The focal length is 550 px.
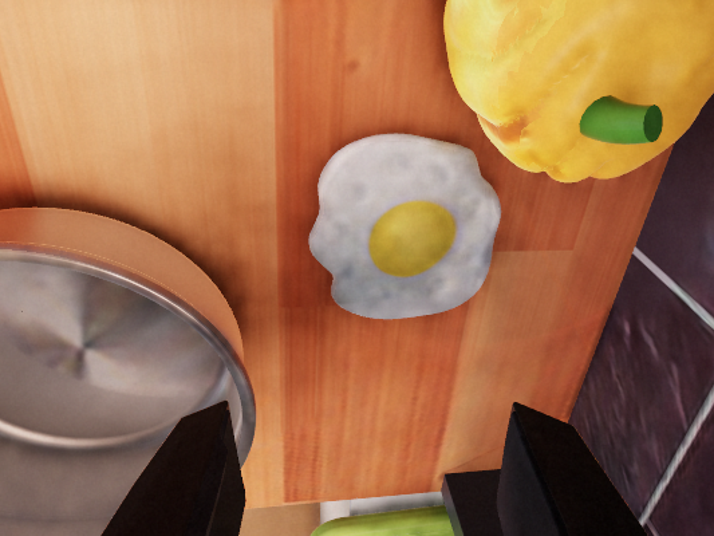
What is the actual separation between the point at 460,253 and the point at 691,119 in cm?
6.5

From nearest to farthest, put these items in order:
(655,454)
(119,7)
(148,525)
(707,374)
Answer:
(148,525), (119,7), (707,374), (655,454)

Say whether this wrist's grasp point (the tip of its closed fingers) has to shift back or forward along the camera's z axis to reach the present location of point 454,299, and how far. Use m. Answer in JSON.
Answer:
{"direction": "forward", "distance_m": 0.055}

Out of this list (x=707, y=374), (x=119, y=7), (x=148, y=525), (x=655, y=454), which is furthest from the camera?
(x=655, y=454)

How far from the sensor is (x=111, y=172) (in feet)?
0.439

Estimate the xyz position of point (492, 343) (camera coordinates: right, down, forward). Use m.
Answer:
(0.045, 0.025, 0.182)

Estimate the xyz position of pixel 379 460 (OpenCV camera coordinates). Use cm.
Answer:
(0.9, 7.2, 20.6)

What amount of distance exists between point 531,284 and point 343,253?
63mm

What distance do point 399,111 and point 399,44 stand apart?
0.016 m

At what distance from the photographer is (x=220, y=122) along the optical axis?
0.131 metres

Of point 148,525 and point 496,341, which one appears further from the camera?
point 496,341

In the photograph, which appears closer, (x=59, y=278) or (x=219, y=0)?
(x=219, y=0)

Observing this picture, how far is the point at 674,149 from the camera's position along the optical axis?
15.0cm

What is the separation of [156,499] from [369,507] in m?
0.153

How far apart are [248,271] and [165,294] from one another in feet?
0.128

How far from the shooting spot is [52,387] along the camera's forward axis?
0.536 ft

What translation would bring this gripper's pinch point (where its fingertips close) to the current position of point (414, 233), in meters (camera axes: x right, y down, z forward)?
(0.012, -0.046, 0.037)

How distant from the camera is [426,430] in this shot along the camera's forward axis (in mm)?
201

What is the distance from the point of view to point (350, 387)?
0.603ft

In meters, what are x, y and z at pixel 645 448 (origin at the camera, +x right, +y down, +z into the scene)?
(0.087, 0.055, 0.165)

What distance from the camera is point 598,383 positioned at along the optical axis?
18.9cm

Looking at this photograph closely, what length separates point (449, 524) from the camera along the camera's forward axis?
0.217 meters

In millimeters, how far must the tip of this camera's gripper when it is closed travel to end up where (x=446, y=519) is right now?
132

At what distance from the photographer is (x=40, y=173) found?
0.132 meters

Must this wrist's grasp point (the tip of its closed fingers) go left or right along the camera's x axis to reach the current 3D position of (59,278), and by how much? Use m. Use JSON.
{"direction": "left", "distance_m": 0.080}

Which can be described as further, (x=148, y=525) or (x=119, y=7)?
(x=119, y=7)

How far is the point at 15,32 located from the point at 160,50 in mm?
28
